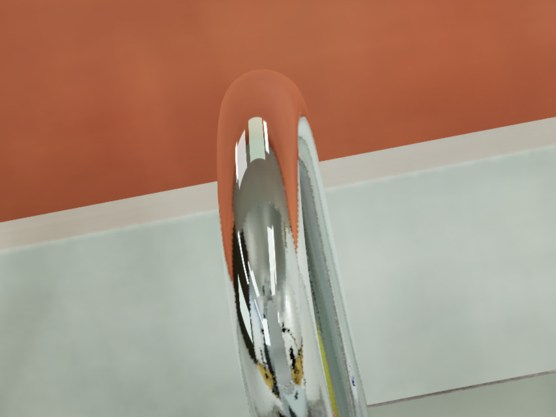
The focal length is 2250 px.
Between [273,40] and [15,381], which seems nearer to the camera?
[273,40]

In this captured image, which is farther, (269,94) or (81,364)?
(81,364)

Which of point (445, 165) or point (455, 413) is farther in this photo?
point (455, 413)

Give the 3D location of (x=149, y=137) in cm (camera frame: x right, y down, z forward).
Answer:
(-4.2, -2.3, 73.7)

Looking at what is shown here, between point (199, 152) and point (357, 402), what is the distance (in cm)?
11.5

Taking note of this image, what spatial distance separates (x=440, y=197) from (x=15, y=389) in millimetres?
164

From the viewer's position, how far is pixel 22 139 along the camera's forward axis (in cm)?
73.3

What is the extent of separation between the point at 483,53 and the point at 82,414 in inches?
7.70

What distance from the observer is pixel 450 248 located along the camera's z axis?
2.504 feet

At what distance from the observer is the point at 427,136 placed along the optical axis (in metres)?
0.749

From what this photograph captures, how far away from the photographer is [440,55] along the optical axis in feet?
2.387

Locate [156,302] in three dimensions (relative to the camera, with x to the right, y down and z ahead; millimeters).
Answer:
(-41, 32, 765)

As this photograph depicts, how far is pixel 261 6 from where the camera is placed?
2.323 ft

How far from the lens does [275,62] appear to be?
2.371ft

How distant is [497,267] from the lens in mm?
771

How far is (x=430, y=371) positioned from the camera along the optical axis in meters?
0.801

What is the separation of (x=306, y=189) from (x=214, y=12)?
0.368ft

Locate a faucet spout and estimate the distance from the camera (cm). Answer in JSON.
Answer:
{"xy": [276, 174], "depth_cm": 54.0}
